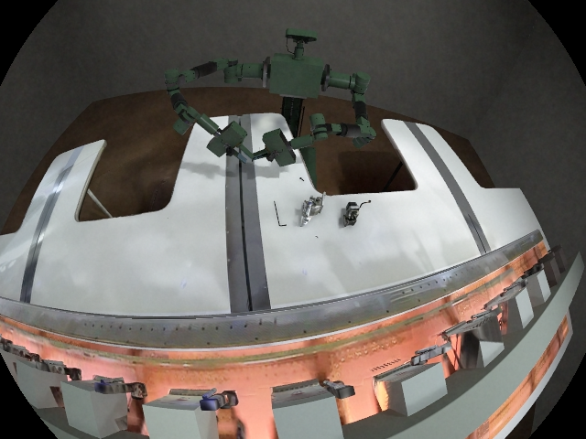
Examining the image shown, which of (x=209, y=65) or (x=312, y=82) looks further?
(x=312, y=82)

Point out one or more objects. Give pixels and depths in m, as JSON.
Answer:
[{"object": "silver bracket", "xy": [313, 209], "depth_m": 0.856}]

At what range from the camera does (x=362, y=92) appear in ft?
3.569

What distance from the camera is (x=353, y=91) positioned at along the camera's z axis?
1103 mm

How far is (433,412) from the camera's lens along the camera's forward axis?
306 mm

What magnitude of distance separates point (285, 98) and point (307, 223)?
97.9cm

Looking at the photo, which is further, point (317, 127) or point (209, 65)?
point (209, 65)

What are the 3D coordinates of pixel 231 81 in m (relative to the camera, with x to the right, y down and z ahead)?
(-0.349, -0.778, 1.053)

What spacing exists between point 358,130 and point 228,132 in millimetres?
523

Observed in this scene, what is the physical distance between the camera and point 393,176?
5.873 ft

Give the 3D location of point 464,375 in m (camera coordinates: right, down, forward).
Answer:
(0.530, 0.482, 0.414)

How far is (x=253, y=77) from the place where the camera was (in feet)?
3.411

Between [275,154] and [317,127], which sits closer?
[317,127]

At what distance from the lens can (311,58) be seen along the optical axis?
3.294 feet

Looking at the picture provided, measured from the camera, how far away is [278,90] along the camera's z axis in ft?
3.520

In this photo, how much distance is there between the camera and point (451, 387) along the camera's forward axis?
1.265ft

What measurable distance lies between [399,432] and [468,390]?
0.224 metres

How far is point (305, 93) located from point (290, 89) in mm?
85
